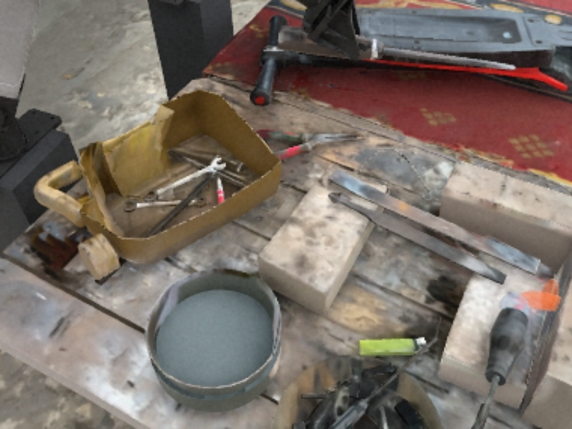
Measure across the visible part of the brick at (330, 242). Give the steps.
Actual size ~ 10.4 cm
Opposite edges: (287, 218), (356, 257)
Apparent size = sqrt((356 - 287)**2 + (257 - 218)**2) = 79 px
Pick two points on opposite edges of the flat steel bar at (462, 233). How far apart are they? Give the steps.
Actual size ~ 29.2 cm
Opposite edges: (329, 174), (537, 267)
Apparent size = sqrt((537 - 329)**2 + (267 - 174)**2) = 228 px
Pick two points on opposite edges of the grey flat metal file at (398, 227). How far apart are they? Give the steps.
Actual size ~ 24.6 cm
Opposite edges: (329, 193), (504, 280)
Apparent size = sqrt((504 - 329)**2 + (280 - 193)**2) = 195 px
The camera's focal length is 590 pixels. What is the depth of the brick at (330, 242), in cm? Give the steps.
Distance from the camera = focal length * actual size / apparent size = 590 * 10.4 / 79 = 77.7 cm
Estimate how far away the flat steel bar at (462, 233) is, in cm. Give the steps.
Distance from the camera = focal length * actual size / apparent size = 590 * 29.2 / 228 = 75.6 cm
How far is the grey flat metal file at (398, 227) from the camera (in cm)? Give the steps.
Distance from the camera = focal length * actual size / apparent size = 590 * 24.6 / 195 = 74.4 cm
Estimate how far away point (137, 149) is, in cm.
87.1
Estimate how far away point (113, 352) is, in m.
0.713
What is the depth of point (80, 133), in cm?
214.5
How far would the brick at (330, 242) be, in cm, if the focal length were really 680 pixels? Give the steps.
Distance from the camera = focal length * actual size / apparent size = 680 * 10.4 / 79 = 89.5 cm
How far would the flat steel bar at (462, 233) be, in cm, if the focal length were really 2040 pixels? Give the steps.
Distance from the camera = focal length * actual size / apparent size = 2040 * 29.2 / 228 = 261.3 cm
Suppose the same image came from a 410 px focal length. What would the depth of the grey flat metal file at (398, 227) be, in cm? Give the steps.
Distance from the camera = focal length * actual size / apparent size = 410 * 24.6 / 195 = 51.7 cm
